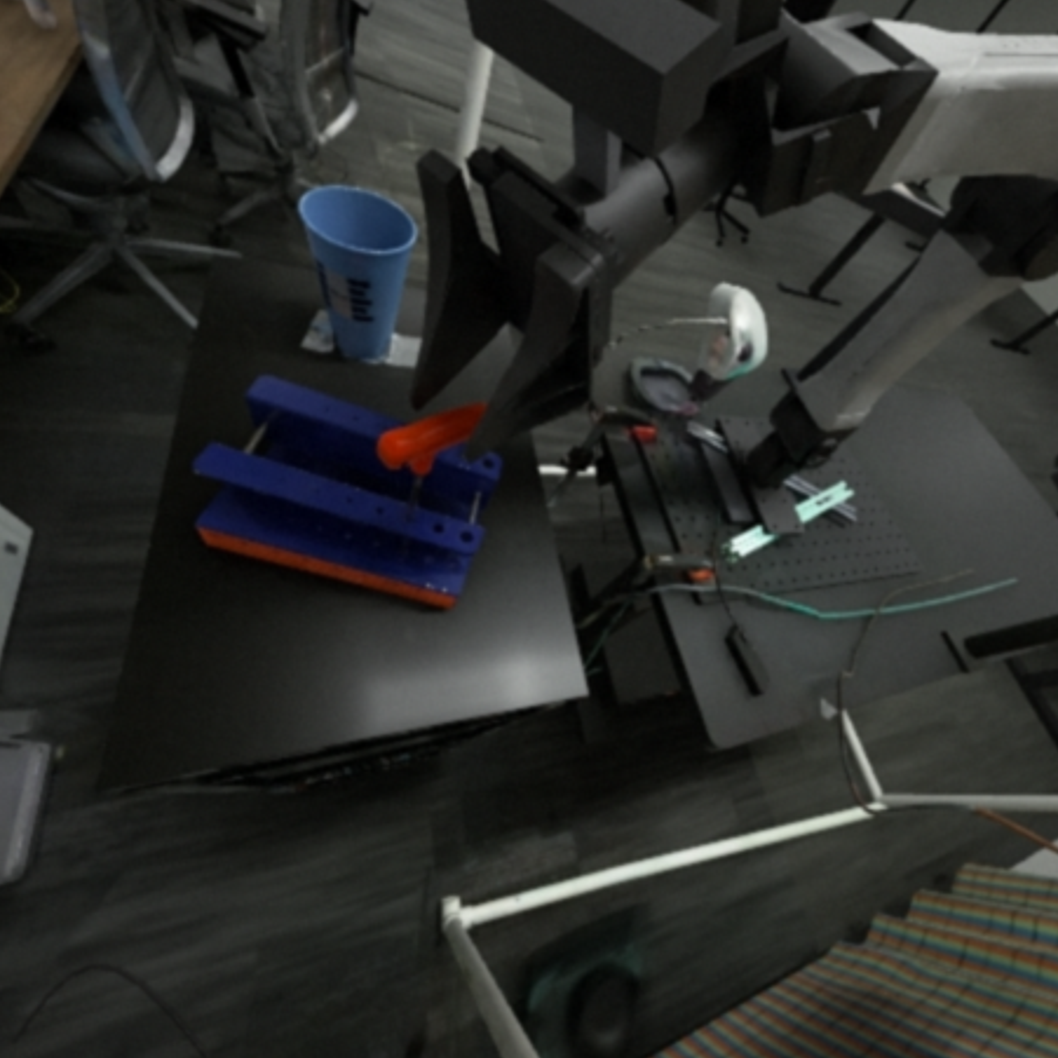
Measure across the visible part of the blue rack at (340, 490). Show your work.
Actual size ~ 13.1 cm
Edges: (312, 571), (369, 410)
Size in pixels = sqrt((369 - 312)**2 + (571 - 410)**2) = 171 px
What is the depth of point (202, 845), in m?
0.942
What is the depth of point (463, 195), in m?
0.196
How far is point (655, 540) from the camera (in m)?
0.588
